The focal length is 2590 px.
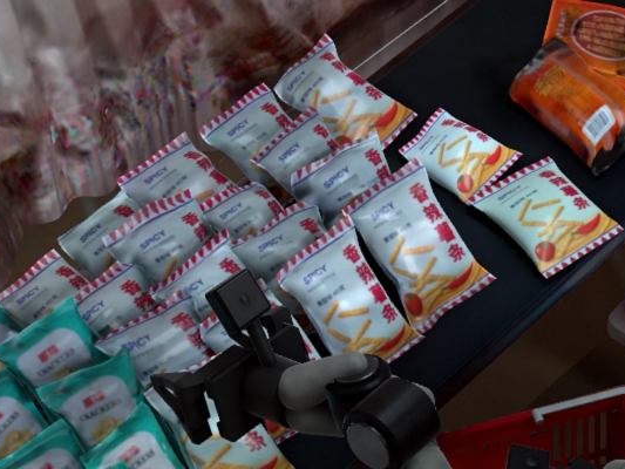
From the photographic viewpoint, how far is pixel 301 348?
2288 millimetres

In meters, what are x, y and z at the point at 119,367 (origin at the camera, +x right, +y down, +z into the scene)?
(-0.186, 0.128, 2.495)

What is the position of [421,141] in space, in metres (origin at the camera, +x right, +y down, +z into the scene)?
(0.117, -0.100, 2.786)

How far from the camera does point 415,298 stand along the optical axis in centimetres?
262.8

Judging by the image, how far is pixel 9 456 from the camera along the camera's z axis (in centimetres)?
244.3

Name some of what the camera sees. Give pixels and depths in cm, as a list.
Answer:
- white snack bag [360,299]: 256.7 cm

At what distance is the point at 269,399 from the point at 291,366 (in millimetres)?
35

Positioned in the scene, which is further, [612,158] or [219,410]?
[612,158]

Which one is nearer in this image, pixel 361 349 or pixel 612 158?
pixel 361 349

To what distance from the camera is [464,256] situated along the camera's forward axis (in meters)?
2.65

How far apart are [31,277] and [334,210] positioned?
316 mm

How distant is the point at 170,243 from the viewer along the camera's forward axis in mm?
2605

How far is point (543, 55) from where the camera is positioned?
9.294 ft

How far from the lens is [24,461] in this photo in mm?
2444

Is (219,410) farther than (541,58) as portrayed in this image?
No

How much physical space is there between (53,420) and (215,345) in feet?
0.57

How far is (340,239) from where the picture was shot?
2.59 metres

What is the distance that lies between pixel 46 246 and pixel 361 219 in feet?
2.68
